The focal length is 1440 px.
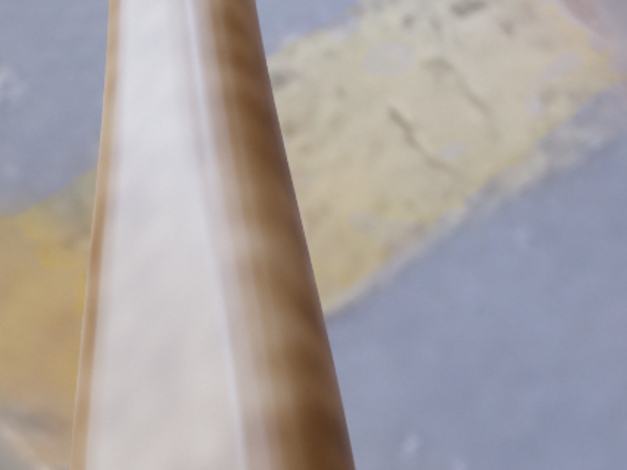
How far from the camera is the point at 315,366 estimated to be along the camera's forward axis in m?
0.074

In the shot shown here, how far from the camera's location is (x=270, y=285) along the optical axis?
7.5cm

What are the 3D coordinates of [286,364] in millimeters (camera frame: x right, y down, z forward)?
(-1, 6, 72)

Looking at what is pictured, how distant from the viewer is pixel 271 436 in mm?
69

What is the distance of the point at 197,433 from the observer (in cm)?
7.1

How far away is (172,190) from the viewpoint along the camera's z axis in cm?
8.2

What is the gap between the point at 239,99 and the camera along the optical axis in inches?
3.37

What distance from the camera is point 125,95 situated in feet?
0.296

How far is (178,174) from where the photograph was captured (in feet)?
0.271

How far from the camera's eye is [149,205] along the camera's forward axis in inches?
3.26

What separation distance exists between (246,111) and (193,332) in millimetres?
16

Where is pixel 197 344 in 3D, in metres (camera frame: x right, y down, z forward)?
(-0.006, 0.006, 0.074)

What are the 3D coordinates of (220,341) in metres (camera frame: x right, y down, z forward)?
(-0.005, 0.005, 0.073)
